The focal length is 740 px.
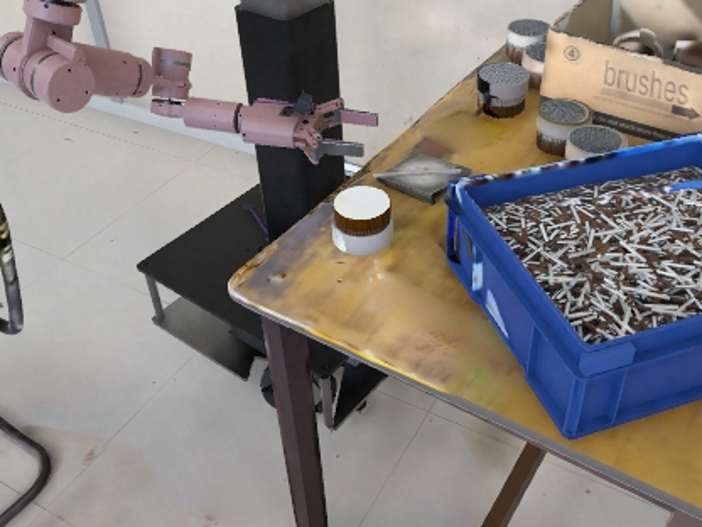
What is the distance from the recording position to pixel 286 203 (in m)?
1.57

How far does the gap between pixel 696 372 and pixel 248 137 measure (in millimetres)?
679

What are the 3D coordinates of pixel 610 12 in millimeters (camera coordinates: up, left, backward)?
(446, -462, -1294)

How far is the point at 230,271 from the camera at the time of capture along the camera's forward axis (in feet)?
5.47

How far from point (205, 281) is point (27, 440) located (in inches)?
21.85

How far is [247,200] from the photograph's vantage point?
1877 mm

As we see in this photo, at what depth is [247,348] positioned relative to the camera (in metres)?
1.72

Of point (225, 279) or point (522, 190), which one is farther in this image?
point (225, 279)

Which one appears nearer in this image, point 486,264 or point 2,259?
point 486,264

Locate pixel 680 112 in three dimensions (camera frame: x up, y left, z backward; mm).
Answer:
(215, -471, -1041)

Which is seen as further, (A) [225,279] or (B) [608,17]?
(A) [225,279]

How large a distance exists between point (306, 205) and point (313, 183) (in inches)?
1.95

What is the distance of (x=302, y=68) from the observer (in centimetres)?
135.2

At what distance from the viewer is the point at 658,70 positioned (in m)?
1.02

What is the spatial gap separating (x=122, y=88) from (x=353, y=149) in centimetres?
34.0

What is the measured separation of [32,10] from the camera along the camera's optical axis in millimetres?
864

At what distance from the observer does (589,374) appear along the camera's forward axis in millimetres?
668
